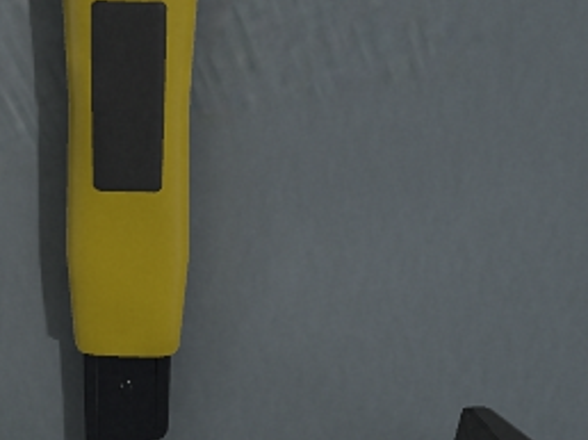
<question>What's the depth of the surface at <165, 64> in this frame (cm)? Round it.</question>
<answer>The camera sees the surface at <165, 64> at a depth of 19 centimeters.</answer>
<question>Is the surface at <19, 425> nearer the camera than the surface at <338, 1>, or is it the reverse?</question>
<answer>Between the surface at <338, 1> and the surface at <19, 425>, the nearer to the camera turns out to be the surface at <338, 1>.</answer>
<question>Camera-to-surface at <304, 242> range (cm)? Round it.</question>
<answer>The camera's distance to the surface at <304, 242> comes out to 24 centimeters.</answer>
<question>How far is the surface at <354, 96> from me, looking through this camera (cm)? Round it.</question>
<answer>The camera sees the surface at <354, 96> at a depth of 22 centimeters.</answer>
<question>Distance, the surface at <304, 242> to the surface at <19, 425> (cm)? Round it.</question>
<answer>The surface at <304, 242> and the surface at <19, 425> sit about 10 centimeters from each other.</answer>
